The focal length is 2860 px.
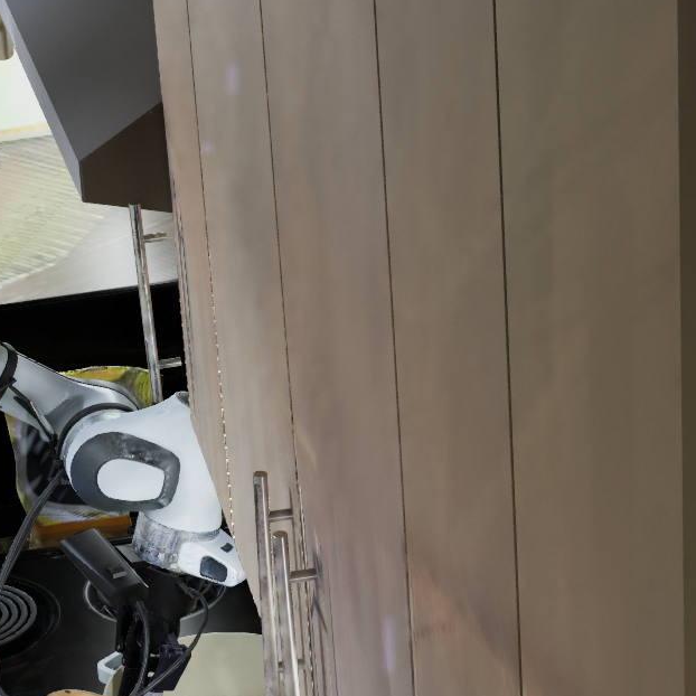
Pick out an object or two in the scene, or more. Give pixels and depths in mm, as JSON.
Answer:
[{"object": "cupboard door", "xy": [588, 629], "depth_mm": 1225}]

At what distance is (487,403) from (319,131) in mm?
429

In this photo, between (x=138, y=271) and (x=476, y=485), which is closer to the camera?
(x=476, y=485)

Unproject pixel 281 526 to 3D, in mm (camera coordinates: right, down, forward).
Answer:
(-52, 138, 2215)

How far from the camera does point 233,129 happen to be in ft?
7.108

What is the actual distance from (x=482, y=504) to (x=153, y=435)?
1577mm

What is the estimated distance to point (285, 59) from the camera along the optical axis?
6.087 ft

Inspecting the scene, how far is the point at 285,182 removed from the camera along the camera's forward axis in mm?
1932

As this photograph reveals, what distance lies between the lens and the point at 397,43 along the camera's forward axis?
1.469 meters

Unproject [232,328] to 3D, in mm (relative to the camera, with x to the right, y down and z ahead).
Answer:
(-95, -16, 2348)

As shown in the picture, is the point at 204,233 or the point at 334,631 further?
the point at 204,233

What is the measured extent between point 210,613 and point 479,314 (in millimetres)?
2171

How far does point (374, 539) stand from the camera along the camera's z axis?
176.7 cm

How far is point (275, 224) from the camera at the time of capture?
2.008 m

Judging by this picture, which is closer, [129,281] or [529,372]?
[529,372]

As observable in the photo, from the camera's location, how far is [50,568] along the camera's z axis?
3616 millimetres

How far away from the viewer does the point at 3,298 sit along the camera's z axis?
3.694 metres

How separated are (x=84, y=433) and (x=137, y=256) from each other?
0.370m
